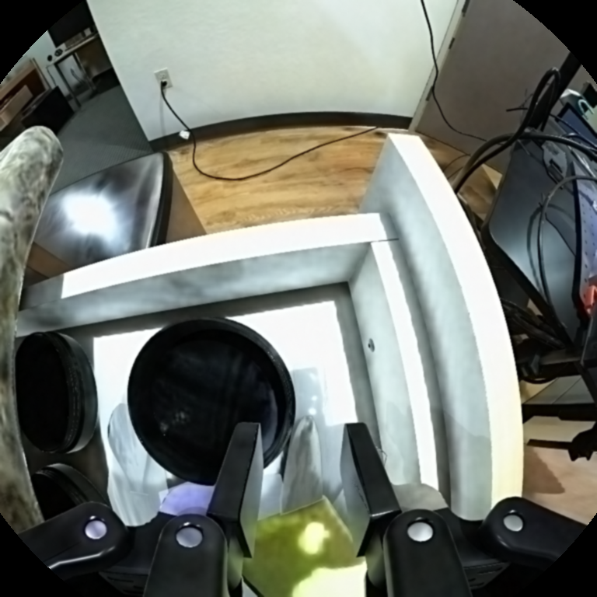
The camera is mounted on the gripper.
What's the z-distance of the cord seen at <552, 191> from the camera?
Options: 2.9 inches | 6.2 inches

6.2 inches

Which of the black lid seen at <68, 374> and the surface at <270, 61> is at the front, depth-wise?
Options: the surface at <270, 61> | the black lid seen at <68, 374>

the black lid seen at <68, 374>

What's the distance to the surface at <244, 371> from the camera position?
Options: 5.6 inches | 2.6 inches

5.6 inches

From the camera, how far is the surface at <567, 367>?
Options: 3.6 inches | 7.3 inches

7.3 inches

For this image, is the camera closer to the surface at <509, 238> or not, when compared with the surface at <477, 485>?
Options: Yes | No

No

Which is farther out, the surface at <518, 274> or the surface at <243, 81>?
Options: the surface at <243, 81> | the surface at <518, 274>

the surface at <243, 81>

